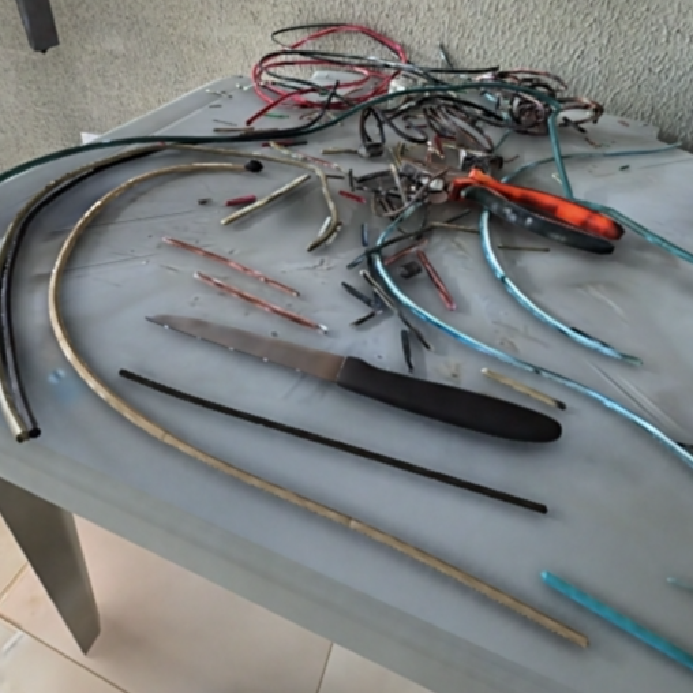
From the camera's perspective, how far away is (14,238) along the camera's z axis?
30.4 cm

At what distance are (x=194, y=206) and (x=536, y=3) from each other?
532 mm

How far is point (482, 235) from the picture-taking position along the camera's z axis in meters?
0.356

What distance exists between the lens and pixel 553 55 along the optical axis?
0.595 meters

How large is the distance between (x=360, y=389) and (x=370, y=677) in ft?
2.317

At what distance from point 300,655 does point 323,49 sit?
0.952 metres

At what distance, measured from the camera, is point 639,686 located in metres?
0.175

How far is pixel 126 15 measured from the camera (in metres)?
0.711

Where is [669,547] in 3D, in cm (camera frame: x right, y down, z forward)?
(13.3, 8.2, 21.1)

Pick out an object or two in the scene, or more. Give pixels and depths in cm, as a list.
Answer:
- knife [461,404]: 22.9 cm
- beige cable [538,618]: 18.0 cm

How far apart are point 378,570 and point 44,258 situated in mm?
287

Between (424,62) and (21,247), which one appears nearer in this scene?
(21,247)

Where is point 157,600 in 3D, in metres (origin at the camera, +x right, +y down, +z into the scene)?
(-0.322, 0.418, 0.776)

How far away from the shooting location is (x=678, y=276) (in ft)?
1.169

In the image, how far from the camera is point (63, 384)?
0.227 meters

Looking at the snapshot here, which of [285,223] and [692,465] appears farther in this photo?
[285,223]

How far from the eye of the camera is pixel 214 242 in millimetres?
326

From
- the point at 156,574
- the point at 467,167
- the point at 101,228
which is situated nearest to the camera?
the point at 101,228
